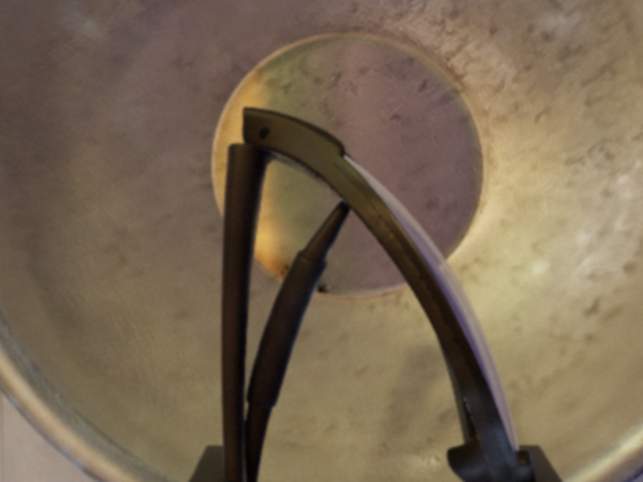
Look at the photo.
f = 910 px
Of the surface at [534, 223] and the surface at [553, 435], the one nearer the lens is the surface at [553, 435].
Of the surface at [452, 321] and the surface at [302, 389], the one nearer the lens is the surface at [452, 321].
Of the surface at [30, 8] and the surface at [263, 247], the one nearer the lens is the surface at [30, 8].
